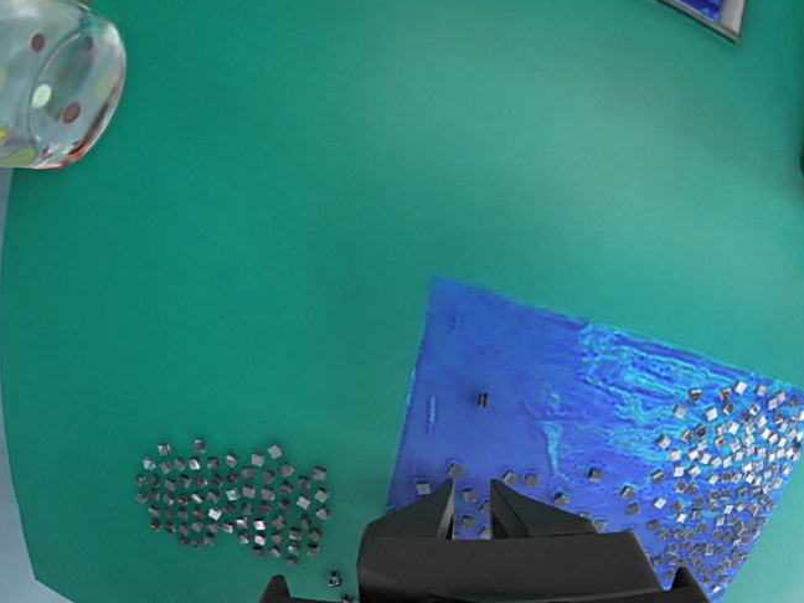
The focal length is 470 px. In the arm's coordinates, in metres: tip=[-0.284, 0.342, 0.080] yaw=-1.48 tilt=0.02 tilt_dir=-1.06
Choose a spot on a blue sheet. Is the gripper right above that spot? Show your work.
Blue sheet: at (566, 403)
Spot straight below the gripper: (468, 463)
Offset right in the image: about 0.044 m
Offset up in the image: about 0.029 m
Image right, in the arm's axes = (cos(yaw), sin(yaw)) = (cos(-1.48), sin(-1.48)) = (0.091, -0.996)
Image up, in the arm's axes = (-sin(yaw), cos(yaw)) = (0.996, 0.091)
Move = offset right * image right + offset up * image up = 0.044 * (0.091, -0.996) + 0.029 * (0.996, 0.091) = (0.033, -0.041) m
New position = tip + move = (-0.284, 0.342) + (0.033, -0.041) = (-0.251, 0.301) m
Distance to move = sqrt(0.033^2 + (-0.041)^2) = 0.053 m
Lined up (within 0.02 m)? 0.053 >= 0.02, so no
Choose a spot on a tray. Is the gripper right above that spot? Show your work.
Tray: at (730, 29)
Spot straight below the gripper: (468, 463)
Offset right in the image: about 0.125 m
Offset up in the image: about 0.213 m
Image right, in the arm's axes = (cos(yaw), sin(yaw)) = (cos(-1.48), sin(-1.48)) = (0.091, -0.996)
Image up, in the arm's axes = (-sin(yaw), cos(yaw)) = (0.996, 0.091)
Move = offset right * image right + offset up * image up = 0.125 * (0.091, -0.996) + 0.213 * (0.996, 0.091) = (0.224, -0.105) m
New position = tip + move = (-0.284, 0.342) + (0.224, -0.105) = (-0.060, 0.237) m
Distance to move = sqrt(0.224^2 + (-0.105)^2) = 0.247 m
Lined up (within 0.02 m)? 0.247 >= 0.02, so no
